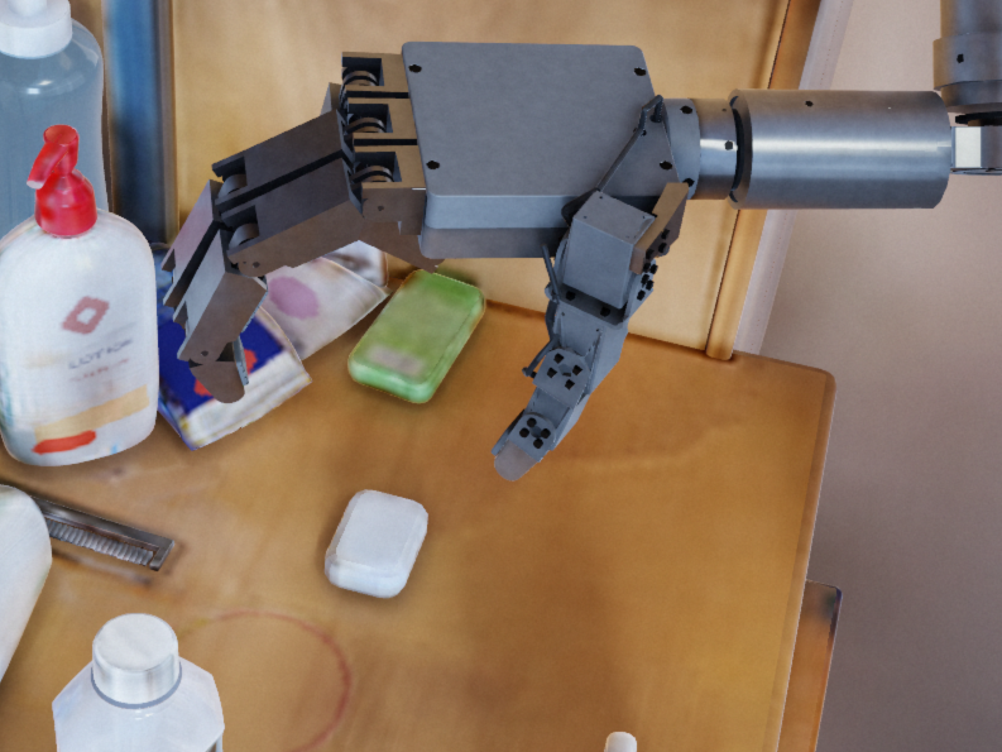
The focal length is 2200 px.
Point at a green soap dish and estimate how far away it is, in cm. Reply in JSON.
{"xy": [447, 311], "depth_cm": 121.4}
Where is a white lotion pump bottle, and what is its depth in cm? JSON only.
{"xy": [58, 349], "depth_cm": 104.9}
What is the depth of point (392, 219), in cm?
86.0
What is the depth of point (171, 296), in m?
0.905
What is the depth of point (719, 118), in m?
0.906
